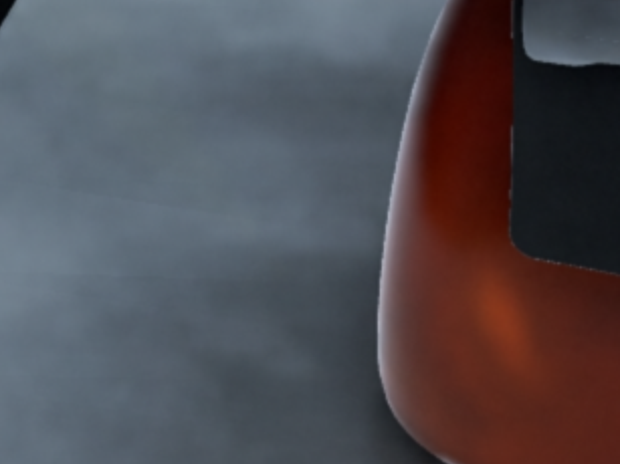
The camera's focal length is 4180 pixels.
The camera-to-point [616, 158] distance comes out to 354 millimeters.
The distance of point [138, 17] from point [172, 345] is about 63 millimeters.
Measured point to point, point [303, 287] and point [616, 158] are 73 millimeters apart.
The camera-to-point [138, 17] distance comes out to 465 millimeters.
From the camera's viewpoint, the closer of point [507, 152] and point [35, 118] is point [507, 152].
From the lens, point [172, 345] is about 413 millimeters away.
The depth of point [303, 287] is 421 millimeters.
